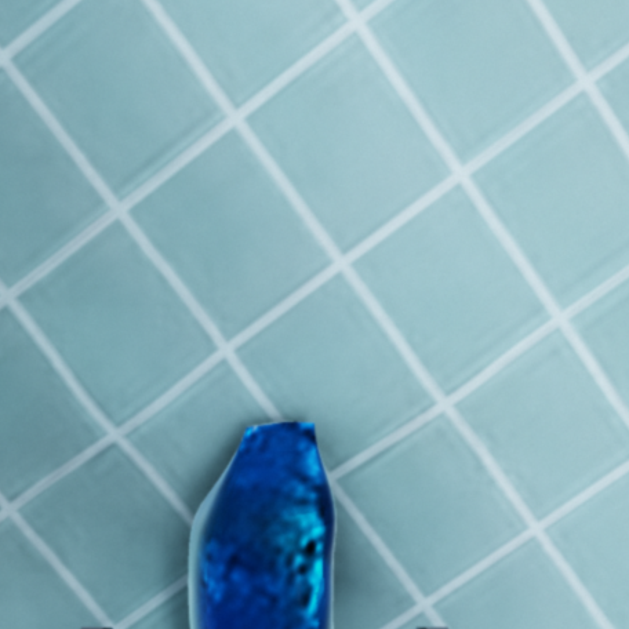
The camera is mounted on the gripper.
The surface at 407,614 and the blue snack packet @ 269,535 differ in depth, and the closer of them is the blue snack packet @ 269,535.
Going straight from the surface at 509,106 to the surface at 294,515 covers 0.12 metres.
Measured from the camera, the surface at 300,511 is 0.20 metres away.
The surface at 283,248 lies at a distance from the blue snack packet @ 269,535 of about 0.07 metres.
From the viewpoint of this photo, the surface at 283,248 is 0.22 metres away.
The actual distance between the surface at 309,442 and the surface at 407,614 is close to 0.06 metres.
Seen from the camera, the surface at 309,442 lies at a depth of 0.21 metres.
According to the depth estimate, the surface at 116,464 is 0.22 metres from the camera.
